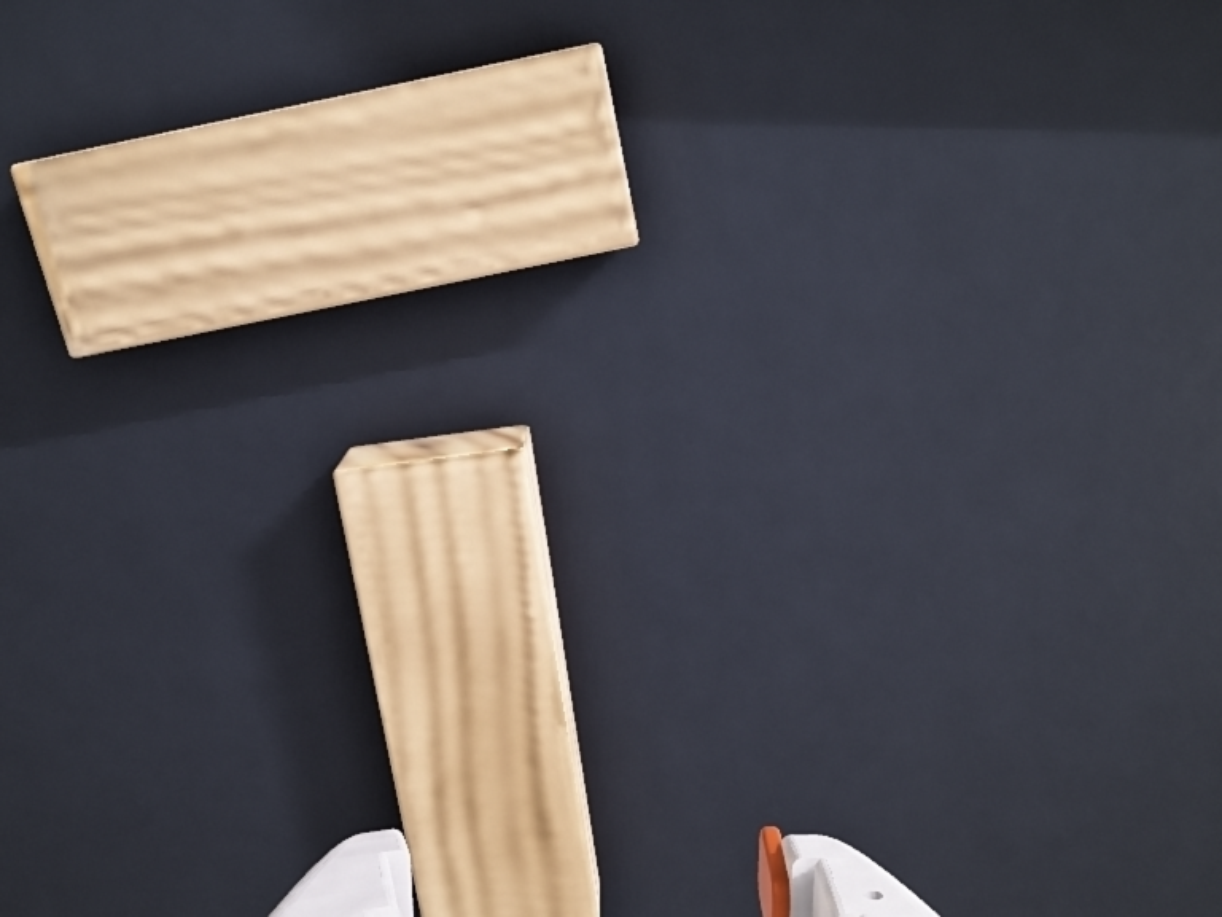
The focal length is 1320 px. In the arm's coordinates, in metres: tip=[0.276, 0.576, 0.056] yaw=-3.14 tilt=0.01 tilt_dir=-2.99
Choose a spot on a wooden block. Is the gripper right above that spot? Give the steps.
Wooden block: at (462, 570)
Going straight down, the gripper lands at: (612, 672)
Gap right in the image ~ -0.018 m
Gap up in the image ~ 0.018 m
Image right, in the arm's axes = (cos(yaw), sin(yaw)) = (cos(-3.14), sin(-3.14)) = (-1.000, -0.002)
Image up, in the arm's axes = (-sin(yaw), cos(yaw)) = (0.002, -1.000)
Move = gap right * image right + gap up * image up = -0.018 * (-1.000, -0.002) + 0.018 * (0.002, -1.000) = (0.018, -0.018) m
Goal = tip + move = (0.276, 0.576) + (0.018, -0.018) = (0.294, 0.558) m
Distance to move = sqrt(0.018**2 + (-0.018)**2) = 0.025 m
Lined up (within 0.02 m)? 0.025 >= 0.02, so no
